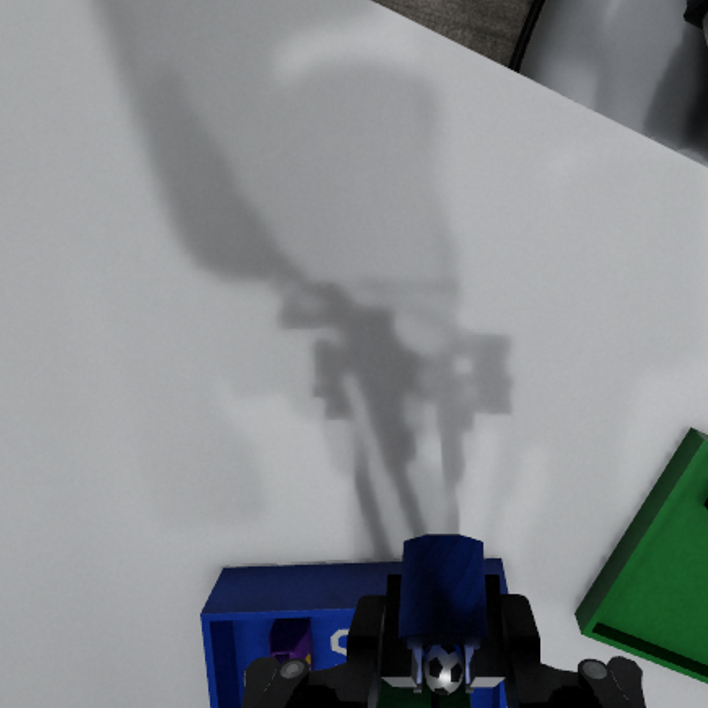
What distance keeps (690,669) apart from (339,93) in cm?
35.0

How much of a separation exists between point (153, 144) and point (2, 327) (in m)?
0.114

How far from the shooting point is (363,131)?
19.1cm

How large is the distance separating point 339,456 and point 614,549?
156 millimetres

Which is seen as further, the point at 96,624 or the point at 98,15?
the point at 96,624

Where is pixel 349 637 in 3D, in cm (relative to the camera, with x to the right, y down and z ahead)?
(0.3, 6.6, 13.7)

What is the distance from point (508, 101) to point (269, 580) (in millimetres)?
262

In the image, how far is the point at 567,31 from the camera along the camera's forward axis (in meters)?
0.524

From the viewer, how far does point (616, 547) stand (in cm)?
25.6

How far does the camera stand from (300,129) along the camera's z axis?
19.6 centimetres

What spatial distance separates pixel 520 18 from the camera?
0.726 meters

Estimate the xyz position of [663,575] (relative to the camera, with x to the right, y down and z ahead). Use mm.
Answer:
(170, 115, 255)

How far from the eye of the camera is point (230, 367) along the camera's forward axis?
0.246 metres

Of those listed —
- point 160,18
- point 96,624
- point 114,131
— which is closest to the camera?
point 160,18

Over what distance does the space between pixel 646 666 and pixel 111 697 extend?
11.74 inches

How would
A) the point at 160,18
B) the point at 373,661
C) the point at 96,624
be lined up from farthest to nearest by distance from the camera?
the point at 96,624 → the point at 160,18 → the point at 373,661

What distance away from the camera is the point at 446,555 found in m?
0.102

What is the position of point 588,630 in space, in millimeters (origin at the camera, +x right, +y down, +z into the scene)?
(129, 140, 264)

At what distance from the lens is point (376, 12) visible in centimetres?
17.1

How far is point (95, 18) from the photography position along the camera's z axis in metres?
0.191

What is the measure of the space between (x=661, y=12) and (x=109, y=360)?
0.734 metres

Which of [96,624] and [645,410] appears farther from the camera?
[96,624]
